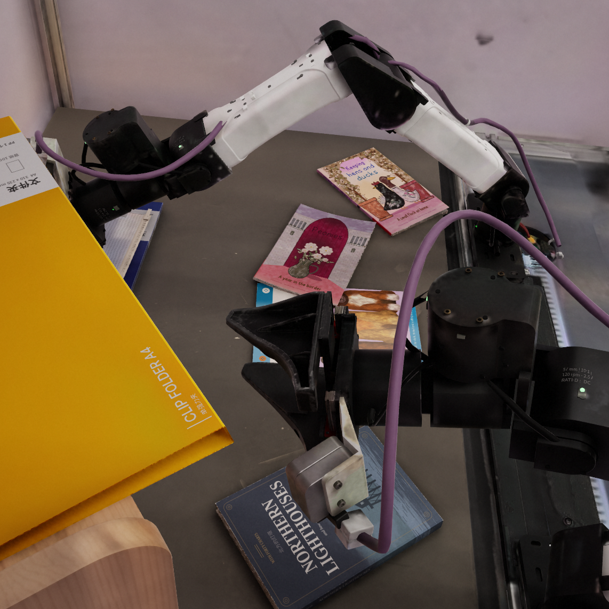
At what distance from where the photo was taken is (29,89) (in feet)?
4.151

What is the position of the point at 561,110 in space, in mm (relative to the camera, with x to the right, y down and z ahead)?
(474, -358, 1345)

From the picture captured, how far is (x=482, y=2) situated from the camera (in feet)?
3.973

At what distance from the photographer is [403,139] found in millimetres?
1410

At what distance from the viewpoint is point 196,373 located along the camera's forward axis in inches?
36.92

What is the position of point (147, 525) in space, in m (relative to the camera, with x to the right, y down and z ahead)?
(-0.066, 0.093, 0.300)

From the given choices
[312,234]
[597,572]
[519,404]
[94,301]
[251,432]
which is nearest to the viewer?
[94,301]

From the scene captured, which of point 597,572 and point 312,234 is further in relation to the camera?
point 312,234

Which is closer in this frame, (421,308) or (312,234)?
(421,308)

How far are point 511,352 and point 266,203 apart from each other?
2.542 feet

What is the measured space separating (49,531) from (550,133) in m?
1.276

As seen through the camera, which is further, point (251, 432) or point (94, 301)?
point (251, 432)

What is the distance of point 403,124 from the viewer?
0.903 m

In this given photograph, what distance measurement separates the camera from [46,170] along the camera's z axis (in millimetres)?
483

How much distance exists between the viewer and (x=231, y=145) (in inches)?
34.95

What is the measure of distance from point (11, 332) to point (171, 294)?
642 mm

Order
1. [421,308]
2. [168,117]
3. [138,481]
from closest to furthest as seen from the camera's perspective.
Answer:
[138,481]
[421,308]
[168,117]

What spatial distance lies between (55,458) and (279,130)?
0.631 metres

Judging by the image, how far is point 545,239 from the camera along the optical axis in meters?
1.254

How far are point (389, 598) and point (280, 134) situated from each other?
0.856 m

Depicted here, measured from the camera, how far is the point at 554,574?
2.121 feet

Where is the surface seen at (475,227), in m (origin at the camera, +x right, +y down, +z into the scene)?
(0.269, -0.120, 1.141)

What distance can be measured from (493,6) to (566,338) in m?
0.578
